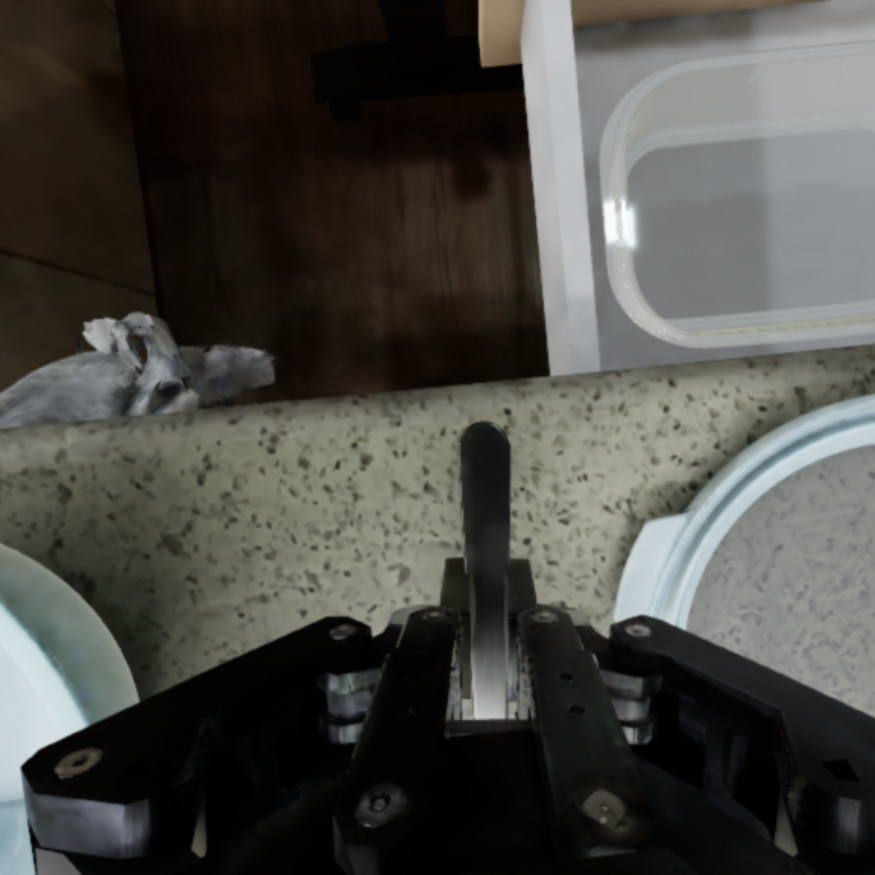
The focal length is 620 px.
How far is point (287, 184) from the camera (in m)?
1.046
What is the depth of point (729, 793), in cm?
10.5
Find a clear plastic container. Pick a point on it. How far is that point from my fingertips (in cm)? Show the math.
Where the fingertips would meet: at (487, 590), depth ≈ 17.5 cm
Clear plastic container: at (728, 175), depth ≈ 33.3 cm
Ahead = object depth - fingertip depth = 33.3 - 17.5 = 15.8 cm
Right of the fingertips ≈ 13.1 cm
Down from the fingertips ≈ -18.4 cm
Straight-line distance = √(ahead² + right² + down²) = √(15.8² + 13.1² + (-18.4)²) = 27.6 cm
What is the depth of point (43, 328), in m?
0.696
